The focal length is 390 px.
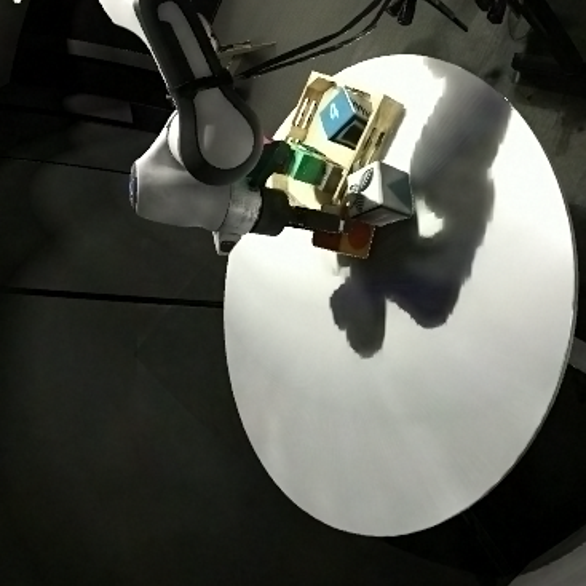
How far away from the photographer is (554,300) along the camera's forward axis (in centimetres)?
39.6

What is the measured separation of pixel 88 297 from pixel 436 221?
1316 mm

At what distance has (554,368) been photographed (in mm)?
388

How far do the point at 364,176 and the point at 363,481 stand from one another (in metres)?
0.53

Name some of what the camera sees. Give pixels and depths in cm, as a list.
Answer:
- square toy (340, 115): 64.2 cm
- green block (307, 163): 70.5 cm

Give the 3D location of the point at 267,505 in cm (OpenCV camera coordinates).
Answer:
(-7.1, 58.8, 96.0)

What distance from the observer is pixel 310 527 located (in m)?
0.94

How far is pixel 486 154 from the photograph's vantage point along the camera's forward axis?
48.6 centimetres

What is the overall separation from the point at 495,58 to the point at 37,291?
1.99m

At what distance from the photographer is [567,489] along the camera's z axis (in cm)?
87.2

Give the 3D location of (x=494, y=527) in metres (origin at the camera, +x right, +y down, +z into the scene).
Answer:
(0.706, 0.821, 1.055)

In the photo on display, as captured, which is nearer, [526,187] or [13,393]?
[526,187]

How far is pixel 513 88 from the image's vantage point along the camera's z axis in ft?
3.66

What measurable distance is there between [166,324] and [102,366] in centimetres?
33.8

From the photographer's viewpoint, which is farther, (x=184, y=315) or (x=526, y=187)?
(x=184, y=315)

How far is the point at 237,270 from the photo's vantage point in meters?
1.15

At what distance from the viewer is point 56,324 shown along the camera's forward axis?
1.16m

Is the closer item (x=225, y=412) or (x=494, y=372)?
(x=494, y=372)
